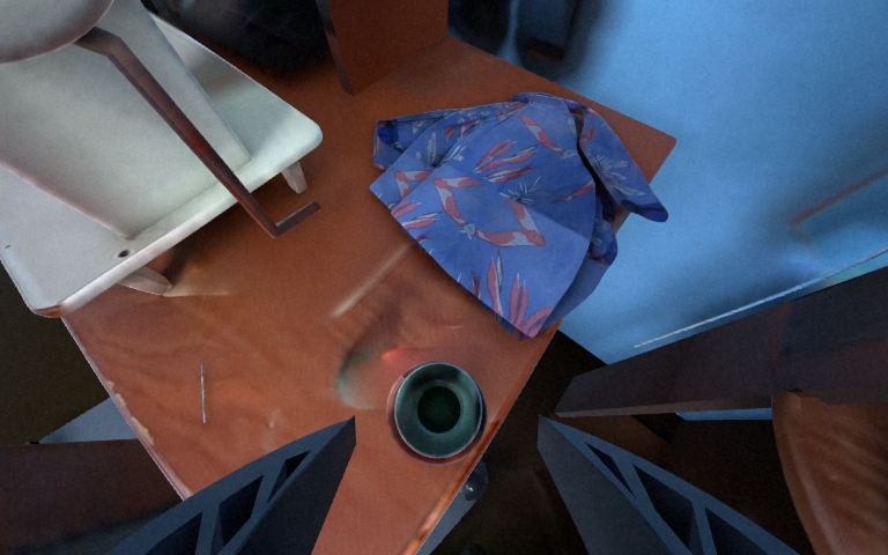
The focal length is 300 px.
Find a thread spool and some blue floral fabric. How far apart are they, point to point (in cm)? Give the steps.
Thread spool: at (434, 394), depth ≈ 8.5 cm
Blue floral fabric: at (547, 243), depth ≈ 21.6 cm
Offset in the image plane ≈ 9.8 cm
Depth offset = 21.6 - 8.5 = 13.1 cm
Distance = √(offset in the image plane² + depth offset²) = √(9.8² + 13.1²) = 16.4 cm
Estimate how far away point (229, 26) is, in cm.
32.6
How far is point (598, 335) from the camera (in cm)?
80.2
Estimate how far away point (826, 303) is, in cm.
28.2
